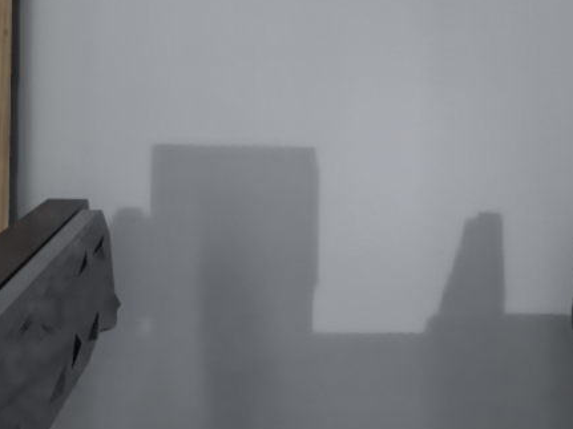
How far do I shift left or right to line up with point x=0, y=20? Answer in a sentence.
Answer: Measured sideways from the fingers, the position of point x=0, y=20 is 5.6 cm to the left.
How far do I shift left or right to line up with point x=182, y=110? Answer in a sentence.
Answer: Measured sideways from the fingers, the position of point x=182, y=110 is 2.8 cm to the left.
How far do I shift left or right to line up with point x=473, y=217? Answer in a sentence.
Answer: Measured sideways from the fingers, the position of point x=473, y=217 is 2.3 cm to the right.
